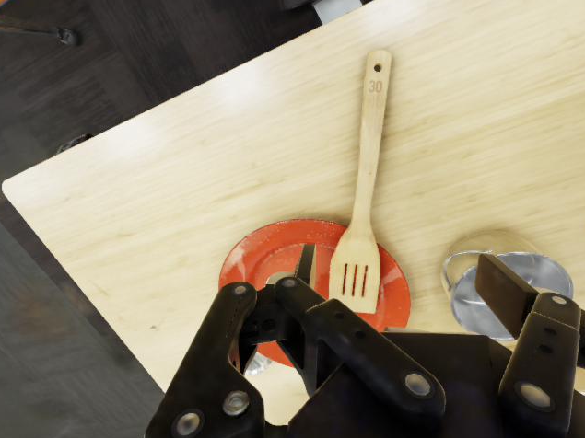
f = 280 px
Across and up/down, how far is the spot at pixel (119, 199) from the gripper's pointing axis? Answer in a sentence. You'd move 32.6 centimeters left and 2.7 centimeters down.
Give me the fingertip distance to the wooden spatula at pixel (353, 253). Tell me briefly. roughly 16.2 centimeters
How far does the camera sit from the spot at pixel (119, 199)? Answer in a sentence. It's about 37.3 centimeters away.
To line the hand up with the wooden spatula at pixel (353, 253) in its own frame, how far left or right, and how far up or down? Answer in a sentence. It's 1.2 centimeters left and 7.5 centimeters down.
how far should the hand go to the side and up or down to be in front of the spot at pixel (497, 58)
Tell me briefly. Roughly 12.0 centimeters right and 13.5 centimeters up.
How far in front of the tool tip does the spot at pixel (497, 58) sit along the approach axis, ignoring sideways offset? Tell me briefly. 14.9 centimeters in the pointing direction.
